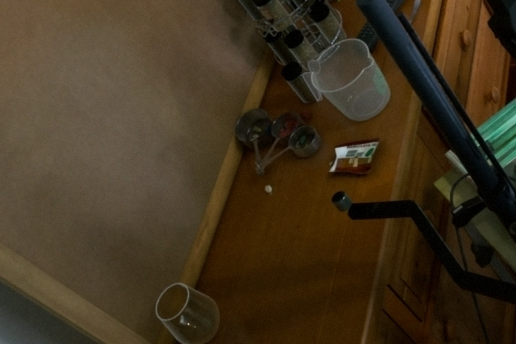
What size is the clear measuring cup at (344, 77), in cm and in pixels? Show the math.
Physical span ≈ 16.2 cm
Endpoints: (327, 49), (369, 118)
Span in the image = √((369 − 327)² + (118 − 49)²) = 81 px
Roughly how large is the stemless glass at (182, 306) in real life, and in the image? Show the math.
Physical span ≈ 11.8 cm
Endpoints: (165, 289), (212, 337)
Span in the image = √((212 − 165)² + (337 − 289)²) = 67 px
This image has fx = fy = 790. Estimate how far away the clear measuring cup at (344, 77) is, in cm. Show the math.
Depth = focal length × physical span ÷ span in the image = 790 × 16.2 ÷ 81 = 158.0 cm
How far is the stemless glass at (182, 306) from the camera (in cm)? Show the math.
Depth = focal length × physical span ÷ span in the image = 790 × 11.8 ÷ 67 = 139.1 cm
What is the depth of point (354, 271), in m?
1.34
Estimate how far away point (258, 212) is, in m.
1.56
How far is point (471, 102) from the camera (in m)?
1.91
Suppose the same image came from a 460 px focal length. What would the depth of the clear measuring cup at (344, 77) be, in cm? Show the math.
Depth = focal length × physical span ÷ span in the image = 460 × 16.2 ÷ 81 = 92.0 cm
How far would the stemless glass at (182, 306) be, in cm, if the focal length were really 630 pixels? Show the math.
Depth = focal length × physical span ÷ span in the image = 630 × 11.8 ÷ 67 = 111.0 cm
